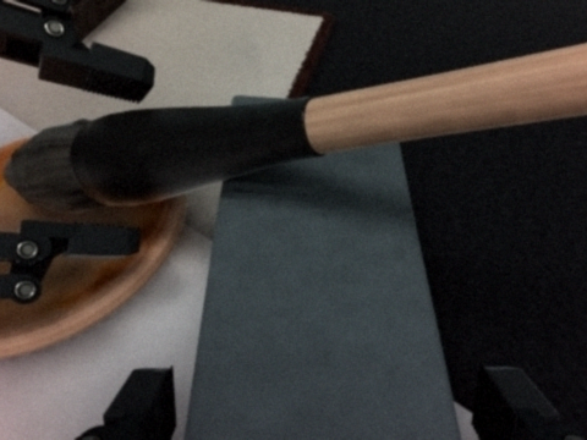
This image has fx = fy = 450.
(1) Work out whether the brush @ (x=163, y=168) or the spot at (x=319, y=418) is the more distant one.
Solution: brush @ (x=163, y=168)
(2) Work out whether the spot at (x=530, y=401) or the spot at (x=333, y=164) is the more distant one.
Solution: spot at (x=333, y=164)
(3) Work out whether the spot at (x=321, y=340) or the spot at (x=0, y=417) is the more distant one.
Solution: spot at (x=0, y=417)
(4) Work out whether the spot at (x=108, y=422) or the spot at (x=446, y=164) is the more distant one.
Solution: spot at (x=446, y=164)
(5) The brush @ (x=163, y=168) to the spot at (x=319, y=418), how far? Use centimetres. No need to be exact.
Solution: 7
